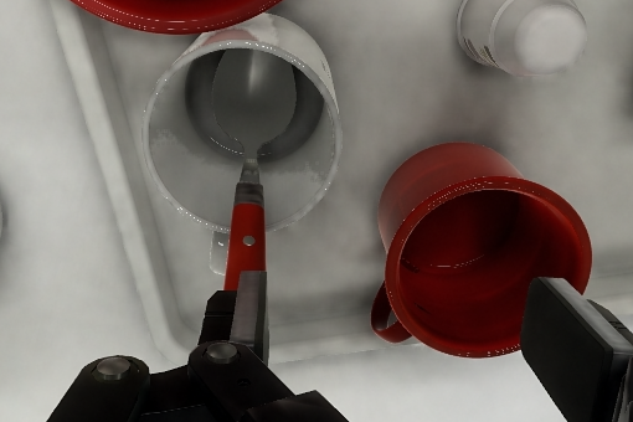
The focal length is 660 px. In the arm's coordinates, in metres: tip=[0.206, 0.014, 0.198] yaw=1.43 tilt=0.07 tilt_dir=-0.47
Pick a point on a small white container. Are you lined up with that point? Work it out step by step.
Small white container: pixel (511, 5)
Spot straight below the gripper: (337, 108)
Error right in the image: about 0.066 m
Error up in the image: about 0.058 m
Image right, in the arm's axes = (cos(yaw), sin(yaw)) = (cos(1.43), sin(1.43)) = (0.140, 0.990)
Image up, in the arm's axes = (-sin(yaw), cos(yaw)) = (-0.990, 0.140)
Move = error right * image right + error up * image up = 0.066 * (0.140, 0.990) + 0.058 * (-0.990, 0.140) = (-0.048, 0.073) m
New position = tip + move = (0.206, 0.014) + (-0.048, 0.073) = (0.158, 0.087) m
Length of the move = sqrt((-0.048)^2 + 0.073^2) = 0.087 m
Lined up (within 0.02 m)? 0.087 >= 0.02, so no
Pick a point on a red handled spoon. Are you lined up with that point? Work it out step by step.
Red handled spoon: pixel (261, 112)
Spot straight below the gripper: (337, 108)
Error right in the image: about -0.040 m
Error up in the image: about 0.003 m
Image right, in the arm's axes = (cos(yaw), sin(yaw)) = (cos(1.43), sin(1.43)) = (0.140, 0.990)
Image up, in the arm's axes = (-sin(yaw), cos(yaw)) = (-0.990, 0.140)
Move = error right * image right + error up * image up = -0.040 * (0.140, 0.990) + 0.003 * (-0.990, 0.140) = (-0.009, -0.039) m
New position = tip + move = (0.206, 0.014) + (-0.009, -0.039) = (0.197, -0.025) m
Length of the move = sqrt((-0.009)^2 + (-0.039)^2) = 0.040 m
Lined up (within 0.02 m)? 0.040 >= 0.02, so no
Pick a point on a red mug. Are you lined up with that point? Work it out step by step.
Red mug: pixel (436, 284)
Spot straight below the gripper: (337, 108)
Error right in the image: about 0.060 m
Error up in the image: about -0.094 m
Image right, in the arm's axes = (cos(yaw), sin(yaw)) = (cos(1.43), sin(1.43)) = (0.140, 0.990)
Image up, in the arm's axes = (-sin(yaw), cos(yaw)) = (-0.990, 0.140)
Move = error right * image right + error up * image up = 0.060 * (0.140, 0.990) + (-0.094) * (-0.990, 0.140) = (0.101, 0.046) m
New position = tip + move = (0.206, 0.014) + (0.101, 0.046) = (0.307, 0.060) m
Length of the move = sqrt(0.101^2 + 0.046^2) = 0.111 m
Lined up (within 0.02 m)? 0.111 >= 0.02, so no
